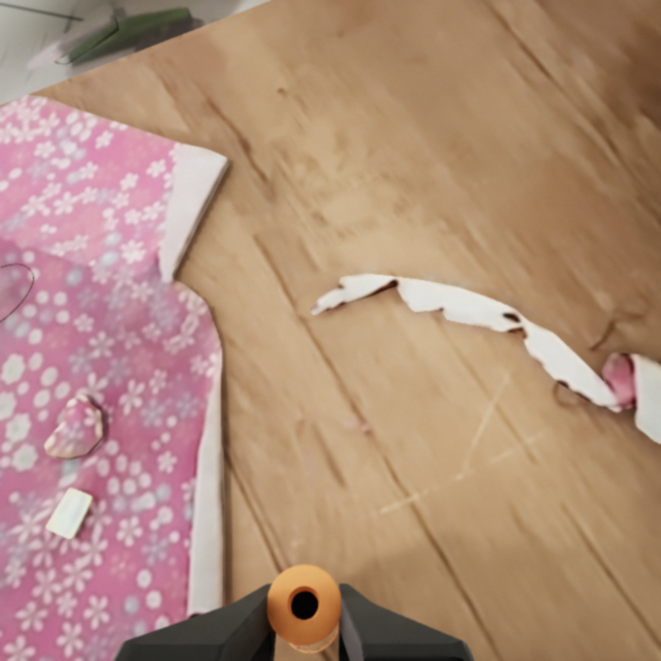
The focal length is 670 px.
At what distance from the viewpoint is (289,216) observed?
298 millimetres

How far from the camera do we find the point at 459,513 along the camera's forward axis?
24.1 centimetres

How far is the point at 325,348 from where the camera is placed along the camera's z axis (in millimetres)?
269

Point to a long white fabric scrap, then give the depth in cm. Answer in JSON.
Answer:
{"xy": [619, 391], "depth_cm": 25.6}

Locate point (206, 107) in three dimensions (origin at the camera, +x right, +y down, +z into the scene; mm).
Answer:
(-61, -109, 325)

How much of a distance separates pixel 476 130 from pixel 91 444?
0.223 metres

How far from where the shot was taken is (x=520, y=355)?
0.268 metres

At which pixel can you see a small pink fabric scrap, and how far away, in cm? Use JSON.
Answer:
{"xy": [72, 430], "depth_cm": 24.6}

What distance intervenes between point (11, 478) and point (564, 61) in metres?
0.319

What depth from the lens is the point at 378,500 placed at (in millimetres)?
243

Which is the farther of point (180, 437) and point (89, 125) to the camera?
point (89, 125)

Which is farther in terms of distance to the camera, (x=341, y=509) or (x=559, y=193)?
(x=559, y=193)

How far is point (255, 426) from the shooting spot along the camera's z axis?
0.836ft

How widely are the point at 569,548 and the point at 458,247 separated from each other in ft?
0.425

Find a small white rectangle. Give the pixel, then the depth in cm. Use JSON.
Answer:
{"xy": [66, 521], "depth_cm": 23.4}

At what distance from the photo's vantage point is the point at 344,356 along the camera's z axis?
0.878 ft

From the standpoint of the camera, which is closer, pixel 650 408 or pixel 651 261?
pixel 650 408

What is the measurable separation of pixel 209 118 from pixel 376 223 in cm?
10.0

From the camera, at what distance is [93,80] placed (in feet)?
1.093

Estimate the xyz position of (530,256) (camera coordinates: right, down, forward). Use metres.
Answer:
(0.087, -0.032, 0.289)
